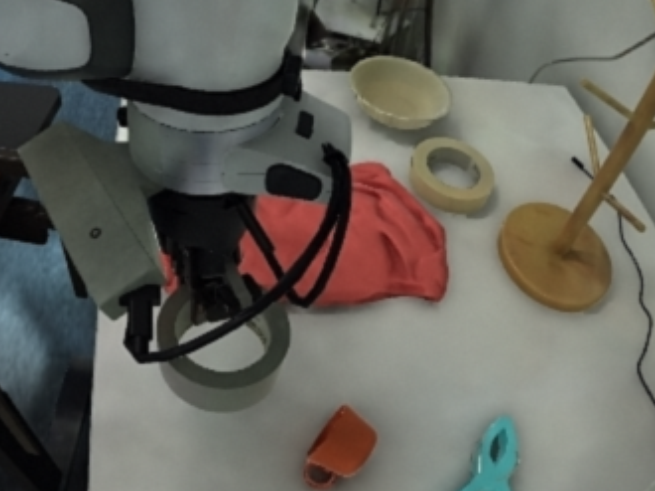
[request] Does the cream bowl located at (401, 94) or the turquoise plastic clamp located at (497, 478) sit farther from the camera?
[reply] cream bowl
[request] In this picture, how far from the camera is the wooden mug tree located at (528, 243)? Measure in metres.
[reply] 0.689
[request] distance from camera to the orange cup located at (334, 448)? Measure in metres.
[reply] 0.459
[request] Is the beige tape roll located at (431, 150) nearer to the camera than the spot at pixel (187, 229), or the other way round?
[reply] spot at pixel (187, 229)
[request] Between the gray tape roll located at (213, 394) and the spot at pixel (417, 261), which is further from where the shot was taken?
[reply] spot at pixel (417, 261)
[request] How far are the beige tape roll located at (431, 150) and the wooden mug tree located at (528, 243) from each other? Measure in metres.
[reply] 0.177
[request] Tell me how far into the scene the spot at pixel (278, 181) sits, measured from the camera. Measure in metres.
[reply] 0.310
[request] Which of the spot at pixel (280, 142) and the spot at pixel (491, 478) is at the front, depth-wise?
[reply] spot at pixel (280, 142)
